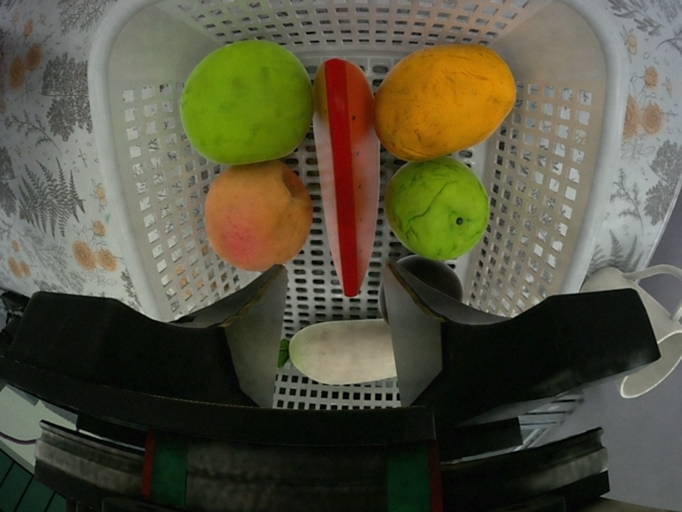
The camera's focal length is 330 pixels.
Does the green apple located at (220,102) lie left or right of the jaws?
Left, as far as I can tell.
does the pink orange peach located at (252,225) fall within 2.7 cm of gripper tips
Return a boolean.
false
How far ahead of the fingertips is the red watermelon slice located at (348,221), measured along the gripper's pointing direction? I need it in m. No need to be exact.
It's 0.04 m.
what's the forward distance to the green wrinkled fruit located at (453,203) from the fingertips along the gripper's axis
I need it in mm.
40 mm in the pointing direction.
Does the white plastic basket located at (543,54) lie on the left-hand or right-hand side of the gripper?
Right, I think.
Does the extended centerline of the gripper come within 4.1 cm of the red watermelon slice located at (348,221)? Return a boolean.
true
